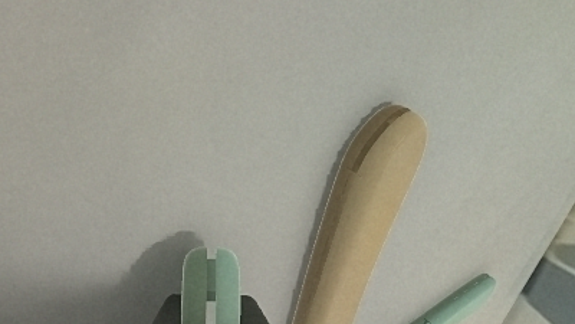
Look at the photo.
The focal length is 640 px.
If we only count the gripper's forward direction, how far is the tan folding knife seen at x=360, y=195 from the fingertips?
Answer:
Something like 24mm.
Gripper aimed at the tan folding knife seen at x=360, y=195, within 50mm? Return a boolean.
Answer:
True
